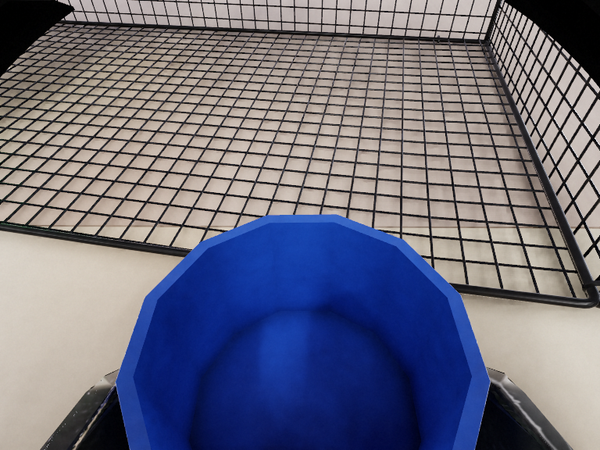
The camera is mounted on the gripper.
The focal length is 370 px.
Left or right: where is the black wire rack @ (580, 262) relative to the jaws?
1: right 2: left
-> 1
Going 7 cm along the direction the fingers point: short of the black wire rack @ (580, 262) still?
1: No 2: Yes
-> 1
